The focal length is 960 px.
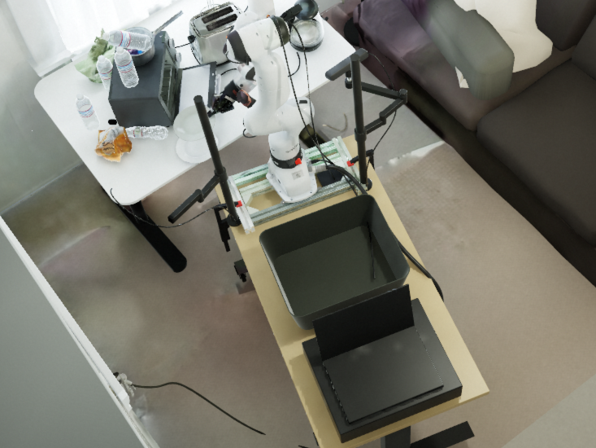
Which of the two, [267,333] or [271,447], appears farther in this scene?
[267,333]

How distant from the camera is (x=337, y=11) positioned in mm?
5179

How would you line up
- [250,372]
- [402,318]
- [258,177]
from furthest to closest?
[250,372], [258,177], [402,318]

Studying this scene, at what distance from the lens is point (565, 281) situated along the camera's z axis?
4.23 m

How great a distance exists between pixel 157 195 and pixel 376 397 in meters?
1.90

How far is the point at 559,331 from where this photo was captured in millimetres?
4113

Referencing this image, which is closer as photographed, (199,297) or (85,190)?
(199,297)

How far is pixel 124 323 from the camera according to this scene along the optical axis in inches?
170.01

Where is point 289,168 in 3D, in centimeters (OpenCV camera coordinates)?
(-3.4, -20.9, 361.8)

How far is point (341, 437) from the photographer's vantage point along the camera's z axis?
315.2 centimetres

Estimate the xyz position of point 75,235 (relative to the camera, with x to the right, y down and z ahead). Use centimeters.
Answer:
(-106.1, 5.6, 458.5)

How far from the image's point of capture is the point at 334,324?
3.15 metres

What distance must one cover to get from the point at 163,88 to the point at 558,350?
1.99 metres

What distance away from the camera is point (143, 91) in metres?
3.77

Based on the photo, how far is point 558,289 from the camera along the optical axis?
166.02 inches

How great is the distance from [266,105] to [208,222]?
1.31 m

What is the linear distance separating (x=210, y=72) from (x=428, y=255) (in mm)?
1284
